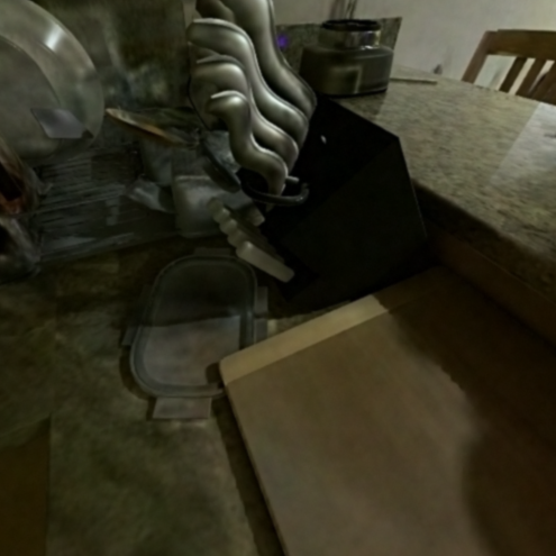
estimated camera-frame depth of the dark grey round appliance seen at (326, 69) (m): 0.56
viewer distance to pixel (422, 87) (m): 0.68
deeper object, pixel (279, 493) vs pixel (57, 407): pixel (57, 407)
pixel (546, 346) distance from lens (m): 0.34
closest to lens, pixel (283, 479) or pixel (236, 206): pixel (283, 479)
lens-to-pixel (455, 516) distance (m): 0.24
